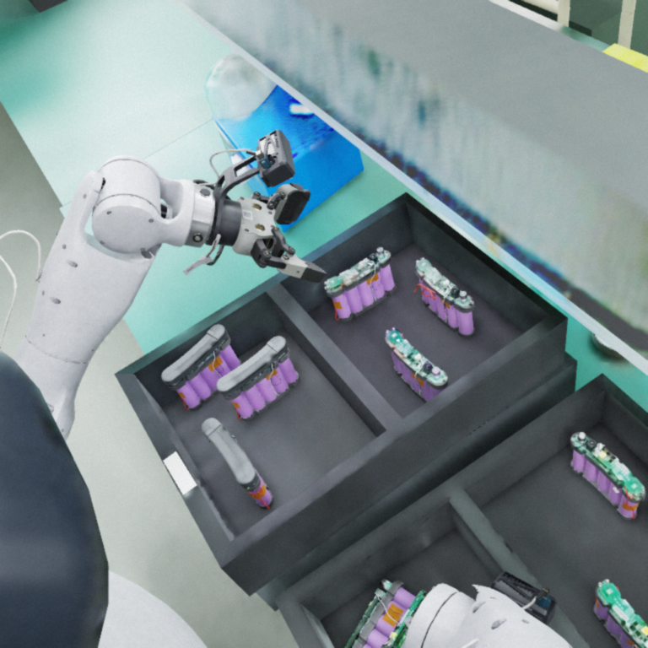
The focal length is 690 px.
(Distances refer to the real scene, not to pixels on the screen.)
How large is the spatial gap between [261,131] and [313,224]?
0.760 feet

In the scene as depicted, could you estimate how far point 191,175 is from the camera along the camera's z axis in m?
1.698

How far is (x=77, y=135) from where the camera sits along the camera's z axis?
1.935 metres

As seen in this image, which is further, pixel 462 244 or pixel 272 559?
pixel 462 244

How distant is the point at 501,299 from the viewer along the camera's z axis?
1035 millimetres

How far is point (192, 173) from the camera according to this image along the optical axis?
1702 mm

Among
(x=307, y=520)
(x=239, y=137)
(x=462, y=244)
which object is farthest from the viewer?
(x=239, y=137)

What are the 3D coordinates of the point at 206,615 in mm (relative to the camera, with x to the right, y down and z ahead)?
(-298, 738, 1742)

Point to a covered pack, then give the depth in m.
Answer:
(219, 365), 1.079 m

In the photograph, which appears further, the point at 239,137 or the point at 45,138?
the point at 45,138

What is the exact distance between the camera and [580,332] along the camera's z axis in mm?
1172

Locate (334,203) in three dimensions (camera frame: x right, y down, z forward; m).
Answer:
(0.023, -0.265, 1.513)

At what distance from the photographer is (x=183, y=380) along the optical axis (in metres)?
1.039

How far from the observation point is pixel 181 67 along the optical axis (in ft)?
6.638

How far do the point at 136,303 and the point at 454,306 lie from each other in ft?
2.468

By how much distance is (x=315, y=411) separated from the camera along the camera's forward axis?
104.4 centimetres

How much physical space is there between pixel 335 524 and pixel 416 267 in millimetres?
404

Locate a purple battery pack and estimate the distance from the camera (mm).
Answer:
(264, 502), 953 mm

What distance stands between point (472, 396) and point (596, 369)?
0.327m
